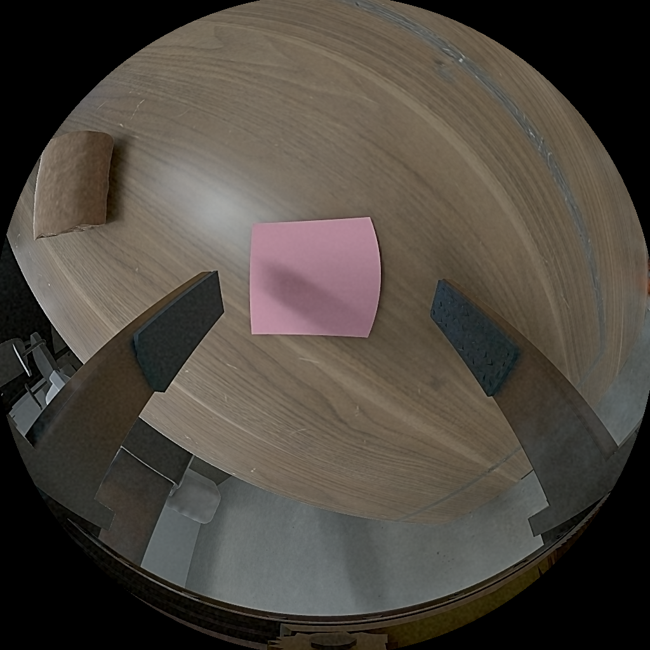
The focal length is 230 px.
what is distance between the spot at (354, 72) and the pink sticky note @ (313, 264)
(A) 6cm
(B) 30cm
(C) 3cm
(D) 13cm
D
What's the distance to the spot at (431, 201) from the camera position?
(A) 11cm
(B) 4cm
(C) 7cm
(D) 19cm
A
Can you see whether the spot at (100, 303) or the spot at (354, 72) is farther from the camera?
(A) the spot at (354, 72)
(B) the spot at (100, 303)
B
